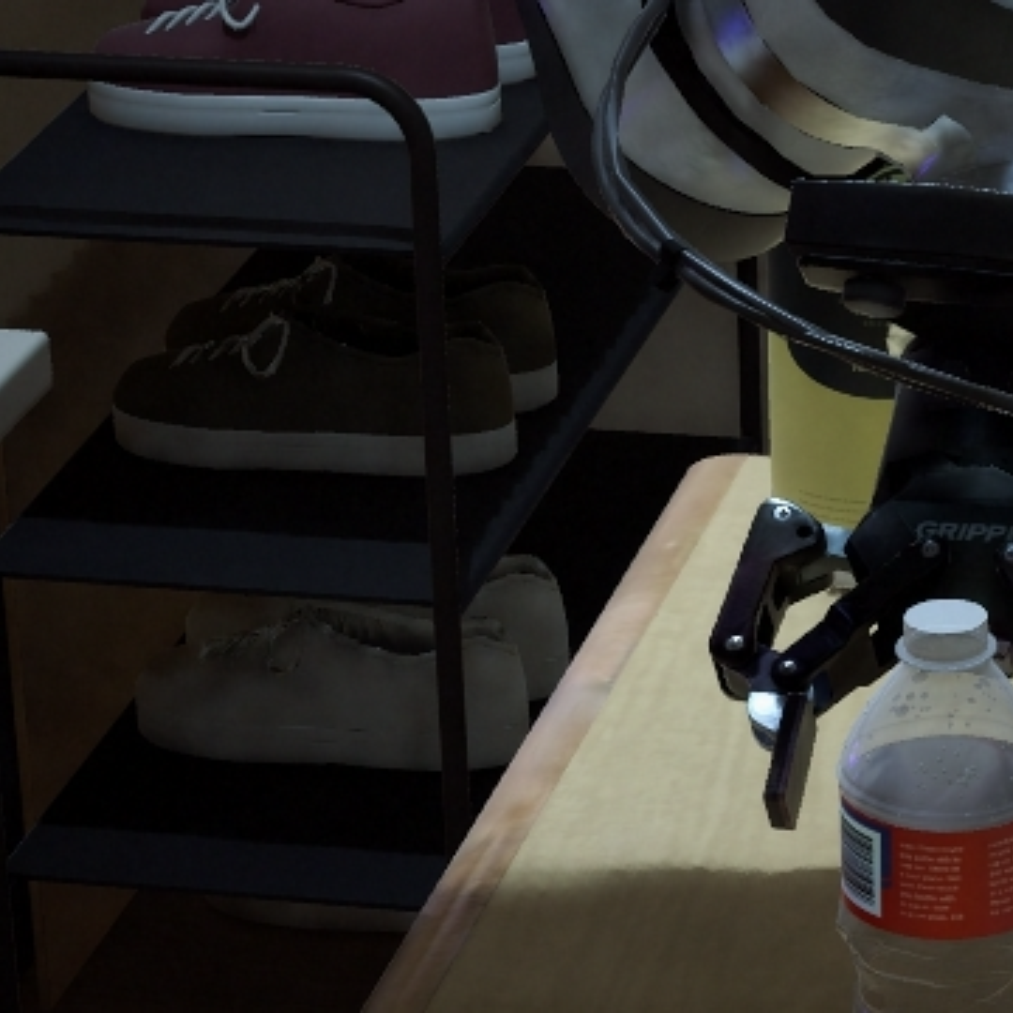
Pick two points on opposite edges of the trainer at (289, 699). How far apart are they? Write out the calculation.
Real span: about 10.0 cm
Endpoints: (286, 762), (294, 604)
Apparent span = sqrt((294 - 286)^2 + (762 - 604)^2) = 158 px
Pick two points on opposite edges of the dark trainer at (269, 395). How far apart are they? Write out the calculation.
Real span: about 9.6 cm
Endpoints: (267, 469), (273, 312)
Apparent span = sqrt((273 - 267)^2 + (469 - 312)^2) = 157 px
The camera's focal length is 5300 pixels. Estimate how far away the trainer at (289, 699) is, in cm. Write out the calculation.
Depth = focal length * real span / apparent span = 5300 * 10.0 / 158 = 335.4 cm
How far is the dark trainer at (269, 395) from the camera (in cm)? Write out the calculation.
Depth = focal length * real span / apparent span = 5300 * 9.6 / 157 = 324.1 cm
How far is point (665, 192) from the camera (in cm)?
171.2
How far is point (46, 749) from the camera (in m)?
3.339
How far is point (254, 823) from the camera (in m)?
3.231
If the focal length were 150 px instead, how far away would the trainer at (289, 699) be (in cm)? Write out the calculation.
Depth = focal length * real span / apparent span = 150 * 10.0 / 158 = 9.5 cm
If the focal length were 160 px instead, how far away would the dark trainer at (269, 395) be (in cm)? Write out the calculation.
Depth = focal length * real span / apparent span = 160 * 9.6 / 157 = 9.8 cm
